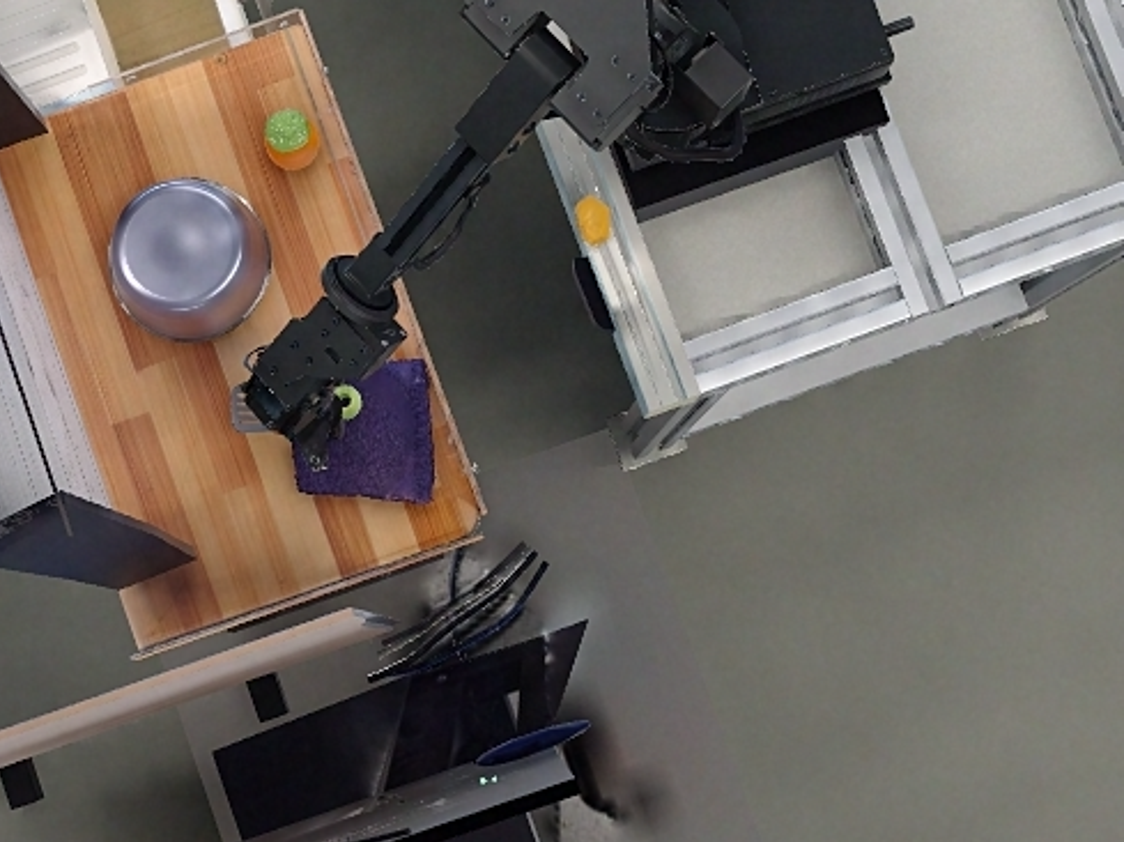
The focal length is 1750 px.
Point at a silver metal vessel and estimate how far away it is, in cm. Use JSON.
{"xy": [217, 256], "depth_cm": 121.9}
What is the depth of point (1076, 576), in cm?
173.8
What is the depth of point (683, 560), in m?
1.758
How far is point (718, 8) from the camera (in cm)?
115.4
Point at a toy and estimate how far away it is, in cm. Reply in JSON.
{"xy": [295, 132], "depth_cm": 122.4}
